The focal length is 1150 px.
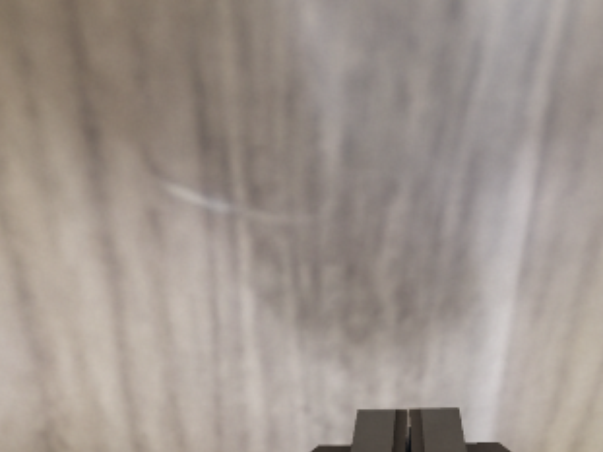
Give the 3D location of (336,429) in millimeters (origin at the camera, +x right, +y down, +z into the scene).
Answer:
(6, 33, 188)

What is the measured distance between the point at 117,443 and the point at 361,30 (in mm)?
95

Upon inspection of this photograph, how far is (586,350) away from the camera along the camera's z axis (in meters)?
0.170

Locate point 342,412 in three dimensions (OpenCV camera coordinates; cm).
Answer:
(0.7, 3.0, 18.4)

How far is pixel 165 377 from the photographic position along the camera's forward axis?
178 mm

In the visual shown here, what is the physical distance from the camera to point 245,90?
0.134m

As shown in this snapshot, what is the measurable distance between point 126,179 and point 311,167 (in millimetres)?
23

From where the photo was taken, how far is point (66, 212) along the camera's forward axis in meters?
0.150

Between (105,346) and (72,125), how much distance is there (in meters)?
0.044

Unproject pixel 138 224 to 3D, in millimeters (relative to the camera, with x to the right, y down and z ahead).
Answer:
(-21, 0, 152)

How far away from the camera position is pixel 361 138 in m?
0.139

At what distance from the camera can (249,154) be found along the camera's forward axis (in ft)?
0.464

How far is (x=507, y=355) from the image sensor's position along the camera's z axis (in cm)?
17.2

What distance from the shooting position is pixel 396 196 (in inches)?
5.76

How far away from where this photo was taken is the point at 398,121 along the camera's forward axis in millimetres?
136
